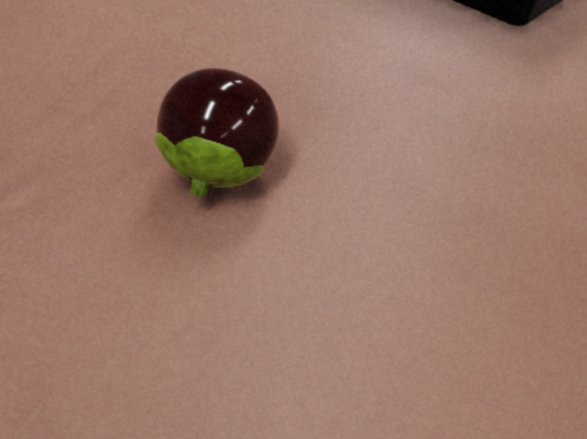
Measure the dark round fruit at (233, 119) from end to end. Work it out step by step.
Real size: about 5.8 cm
Endpoints: (162, 155), (272, 100)
Size in pixels = sqrt((272 - 162)^2 + (155 - 100)^2) = 123 px
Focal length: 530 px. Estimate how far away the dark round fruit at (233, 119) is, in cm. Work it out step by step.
Depth = focal length * real size / size in pixels = 530 * 5.8 / 123 = 25.0 cm
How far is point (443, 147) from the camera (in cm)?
31.5
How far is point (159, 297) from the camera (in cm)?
22.8
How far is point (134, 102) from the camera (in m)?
0.329
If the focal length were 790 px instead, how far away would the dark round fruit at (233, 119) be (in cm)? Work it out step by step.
Depth = focal length * real size / size in pixels = 790 * 5.8 / 123 = 37.3 cm
